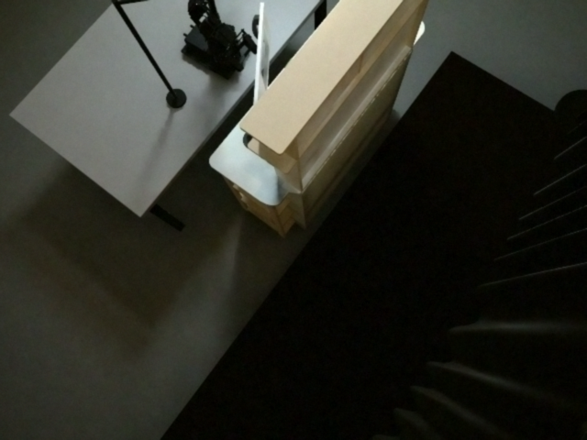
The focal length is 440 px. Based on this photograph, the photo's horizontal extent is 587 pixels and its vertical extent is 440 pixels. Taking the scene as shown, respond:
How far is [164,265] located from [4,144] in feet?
3.187

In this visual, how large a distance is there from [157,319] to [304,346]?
612 millimetres

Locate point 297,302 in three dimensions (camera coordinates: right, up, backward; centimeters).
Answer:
(1.7, -33.7, -180.0)

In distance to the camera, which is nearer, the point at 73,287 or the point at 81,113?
the point at 81,113

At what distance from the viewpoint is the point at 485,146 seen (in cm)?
190.6

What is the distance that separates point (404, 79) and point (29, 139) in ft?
5.708

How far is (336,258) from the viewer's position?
6.012 feet

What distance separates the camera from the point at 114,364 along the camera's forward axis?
179.0 cm

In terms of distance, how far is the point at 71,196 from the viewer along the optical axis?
1964 mm

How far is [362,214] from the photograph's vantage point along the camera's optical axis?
1.867 m

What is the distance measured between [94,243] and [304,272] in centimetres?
91.9

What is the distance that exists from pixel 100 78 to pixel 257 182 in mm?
746

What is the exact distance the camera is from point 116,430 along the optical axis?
1.733 m

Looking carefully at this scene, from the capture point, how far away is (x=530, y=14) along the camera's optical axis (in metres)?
2.044

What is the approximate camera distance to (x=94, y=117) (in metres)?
1.557

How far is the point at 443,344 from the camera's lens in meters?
1.733

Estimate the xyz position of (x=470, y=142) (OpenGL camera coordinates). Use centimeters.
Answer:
(76.3, 33.5, -191.4)

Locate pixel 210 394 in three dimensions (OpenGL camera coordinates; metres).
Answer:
(-0.326, -0.686, -1.738)

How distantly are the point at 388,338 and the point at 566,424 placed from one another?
995 mm

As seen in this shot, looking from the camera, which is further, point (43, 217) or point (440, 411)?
point (43, 217)

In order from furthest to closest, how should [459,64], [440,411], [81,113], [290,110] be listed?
1. [459,64]
2. [81,113]
3. [440,411]
4. [290,110]

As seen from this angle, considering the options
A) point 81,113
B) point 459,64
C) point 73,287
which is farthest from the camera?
point 459,64

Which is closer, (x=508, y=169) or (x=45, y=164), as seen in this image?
(x=508, y=169)
